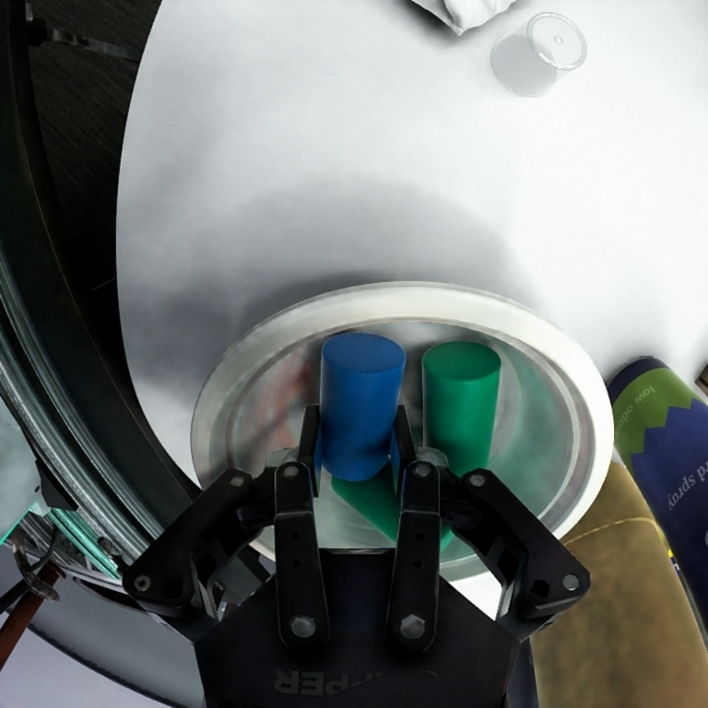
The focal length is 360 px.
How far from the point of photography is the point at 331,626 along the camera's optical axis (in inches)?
2.84

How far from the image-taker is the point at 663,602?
0.303 ft

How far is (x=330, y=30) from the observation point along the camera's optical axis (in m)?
0.098

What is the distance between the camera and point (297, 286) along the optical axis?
0.150m

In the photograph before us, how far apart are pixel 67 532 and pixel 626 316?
1.446 feet

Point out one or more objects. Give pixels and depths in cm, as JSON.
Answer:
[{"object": "clear cap", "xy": [554, 59], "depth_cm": 7.1}, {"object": "blue block", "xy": [370, 359], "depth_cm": 13.3}]

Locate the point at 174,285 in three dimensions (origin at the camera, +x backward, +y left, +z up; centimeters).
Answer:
(-15.5, 8.4, 3.2)

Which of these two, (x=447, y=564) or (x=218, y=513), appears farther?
(x=447, y=564)

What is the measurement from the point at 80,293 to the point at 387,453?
0.185 m

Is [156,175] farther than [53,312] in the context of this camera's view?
No

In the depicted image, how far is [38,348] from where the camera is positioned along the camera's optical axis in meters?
0.171

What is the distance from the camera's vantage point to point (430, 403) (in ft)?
0.454

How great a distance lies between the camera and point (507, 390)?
156mm

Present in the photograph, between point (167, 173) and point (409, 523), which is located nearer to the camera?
point (409, 523)

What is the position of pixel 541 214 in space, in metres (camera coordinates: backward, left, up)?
(-0.124, -0.075, 0.056)

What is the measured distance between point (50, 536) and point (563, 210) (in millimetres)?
530

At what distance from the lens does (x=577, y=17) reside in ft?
0.263

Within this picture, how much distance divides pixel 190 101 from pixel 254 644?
0.186m
